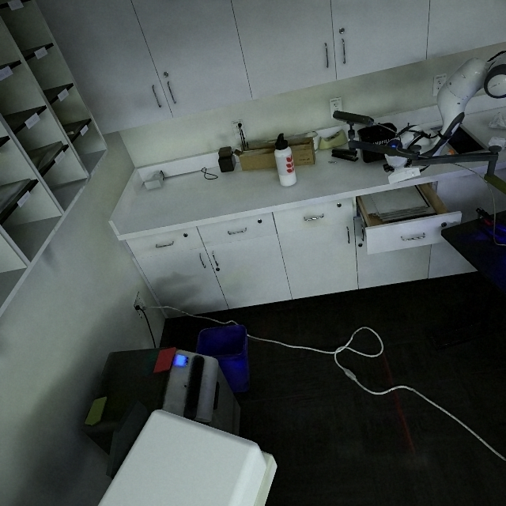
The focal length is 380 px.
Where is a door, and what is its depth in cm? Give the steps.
Pixel: (205, 41)
Edges: (152, 59), (239, 39)
Span in pixels = sqrt((239 - 152)**2 + (59 - 39)**2) = 89 px
Real span ~ 42.9 cm
Depth = focal length * real span / span in pixels = 380 * 42.9 / 89 = 183.2 cm
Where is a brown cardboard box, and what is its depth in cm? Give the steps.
Pixel: (263, 158)
Edges: (254, 143), (256, 169)
Span in pixels = sqrt((256 - 254)**2 + (169 - 143)**2) = 26 px
Real span ~ 15.7 cm
Depth = focal length * real span / span in pixels = 380 * 15.7 / 26 = 229.5 cm
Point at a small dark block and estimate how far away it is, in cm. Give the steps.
Pixel: (227, 152)
Edges: (225, 147), (228, 171)
Span in pixels = sqrt((228 - 225)**2 + (171 - 147)**2) = 24 px
Real span ~ 15.1 cm
Depth = focal length * real span / span in pixels = 380 * 15.1 / 24 = 239.1 cm
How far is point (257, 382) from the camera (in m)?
2.203
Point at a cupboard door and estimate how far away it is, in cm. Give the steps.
Pixel: (249, 269)
Edges: (217, 278), (284, 266)
Span in pixels = sqrt((284 - 217)**2 + (278 - 266)**2) = 68 px
Real span ~ 42.7 cm
Depth = focal length * real span / span in pixels = 380 * 42.7 / 68 = 238.6 cm
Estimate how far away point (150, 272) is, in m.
2.331
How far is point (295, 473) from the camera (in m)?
1.790
